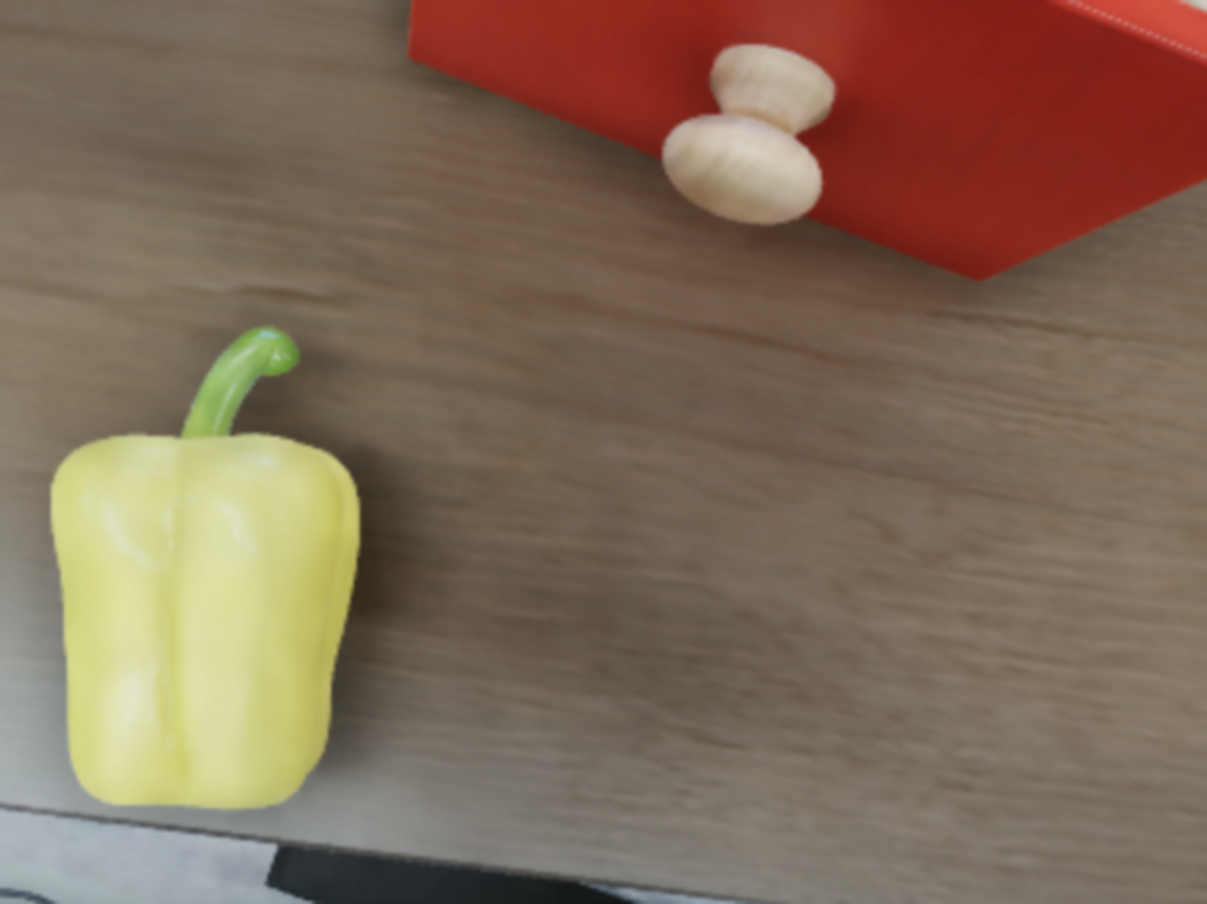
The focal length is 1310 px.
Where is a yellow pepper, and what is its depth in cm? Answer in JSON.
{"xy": [148, 549], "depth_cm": 19.1}
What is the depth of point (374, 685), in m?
0.23
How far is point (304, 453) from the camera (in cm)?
20.0
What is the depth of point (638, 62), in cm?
20.6
